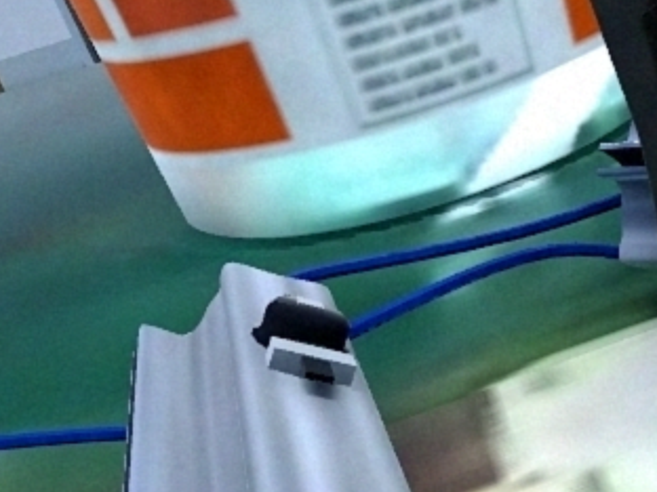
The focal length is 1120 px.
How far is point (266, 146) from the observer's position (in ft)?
1.11

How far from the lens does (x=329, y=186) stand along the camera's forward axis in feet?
1.10

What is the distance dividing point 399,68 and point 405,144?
21 millimetres

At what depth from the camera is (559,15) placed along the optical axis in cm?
32.3

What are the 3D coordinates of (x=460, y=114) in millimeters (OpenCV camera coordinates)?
(37, -37, 323)

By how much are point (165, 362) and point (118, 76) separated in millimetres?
192

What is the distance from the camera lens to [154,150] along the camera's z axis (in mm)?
384

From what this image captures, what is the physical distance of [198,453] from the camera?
0.17 m

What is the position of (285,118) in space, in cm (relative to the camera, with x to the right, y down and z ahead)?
(-1.1, -3.5, 33.1)

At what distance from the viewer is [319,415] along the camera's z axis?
15.2 cm

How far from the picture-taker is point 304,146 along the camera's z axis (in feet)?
1.09

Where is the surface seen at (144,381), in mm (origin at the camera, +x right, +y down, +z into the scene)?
(-28, 22, 186)

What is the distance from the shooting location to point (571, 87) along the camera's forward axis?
0.33m

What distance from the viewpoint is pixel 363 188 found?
33.3 cm
